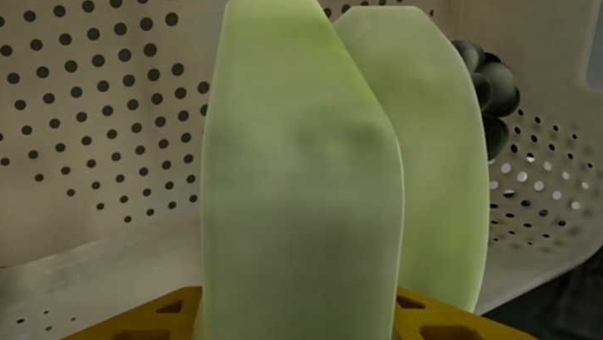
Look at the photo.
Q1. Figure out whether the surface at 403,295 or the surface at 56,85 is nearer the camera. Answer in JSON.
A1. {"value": "surface at 403,295"}

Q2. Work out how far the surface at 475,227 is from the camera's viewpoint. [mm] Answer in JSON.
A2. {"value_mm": 153}

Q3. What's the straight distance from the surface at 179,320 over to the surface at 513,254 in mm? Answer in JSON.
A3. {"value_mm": 271}

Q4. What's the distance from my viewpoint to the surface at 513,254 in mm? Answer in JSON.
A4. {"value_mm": 346}

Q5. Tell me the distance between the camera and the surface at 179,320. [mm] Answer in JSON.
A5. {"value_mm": 116}

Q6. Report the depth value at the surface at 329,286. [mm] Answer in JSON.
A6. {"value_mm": 102}

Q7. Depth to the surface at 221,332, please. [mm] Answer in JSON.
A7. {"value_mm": 106}

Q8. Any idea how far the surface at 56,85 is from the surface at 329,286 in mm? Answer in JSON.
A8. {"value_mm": 231}

